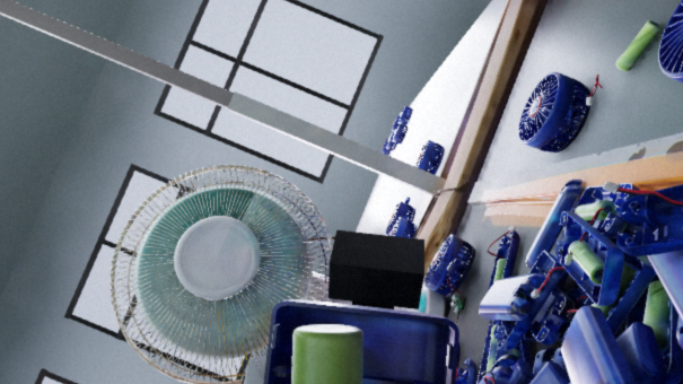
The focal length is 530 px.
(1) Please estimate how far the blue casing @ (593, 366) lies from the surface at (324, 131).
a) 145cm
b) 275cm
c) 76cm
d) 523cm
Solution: c
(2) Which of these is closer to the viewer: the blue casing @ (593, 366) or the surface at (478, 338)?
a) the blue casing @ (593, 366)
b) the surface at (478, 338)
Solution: a
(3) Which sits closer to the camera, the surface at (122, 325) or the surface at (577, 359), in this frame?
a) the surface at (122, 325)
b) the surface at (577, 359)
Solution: b
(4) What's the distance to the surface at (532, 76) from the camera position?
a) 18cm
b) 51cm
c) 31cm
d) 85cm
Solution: d
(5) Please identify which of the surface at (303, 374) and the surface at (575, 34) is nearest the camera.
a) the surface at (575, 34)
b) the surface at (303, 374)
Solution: b
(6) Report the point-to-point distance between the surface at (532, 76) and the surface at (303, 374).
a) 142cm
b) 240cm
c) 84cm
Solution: c
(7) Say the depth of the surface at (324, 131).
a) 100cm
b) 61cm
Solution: a
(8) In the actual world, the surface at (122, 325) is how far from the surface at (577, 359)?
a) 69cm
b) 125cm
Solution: a
